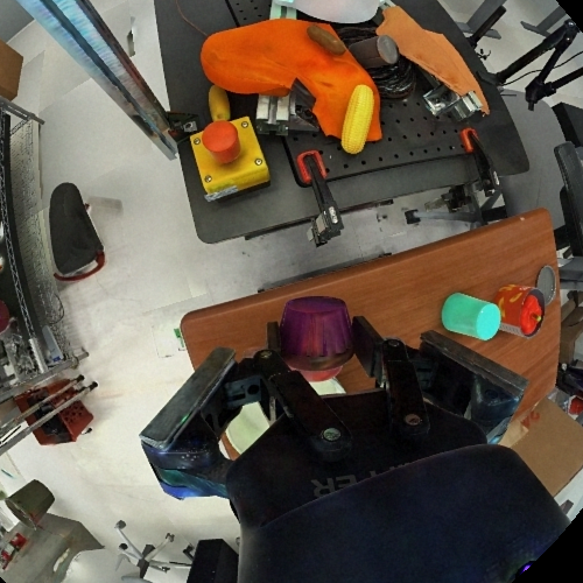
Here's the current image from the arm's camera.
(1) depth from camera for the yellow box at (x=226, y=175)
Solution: Depth: 26.9 cm.
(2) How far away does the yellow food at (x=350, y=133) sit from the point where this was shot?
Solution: Maybe 28.4 cm.
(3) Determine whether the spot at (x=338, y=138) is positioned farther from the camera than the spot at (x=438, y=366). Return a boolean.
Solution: true
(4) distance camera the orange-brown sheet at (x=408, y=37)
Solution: Around 25.7 cm.
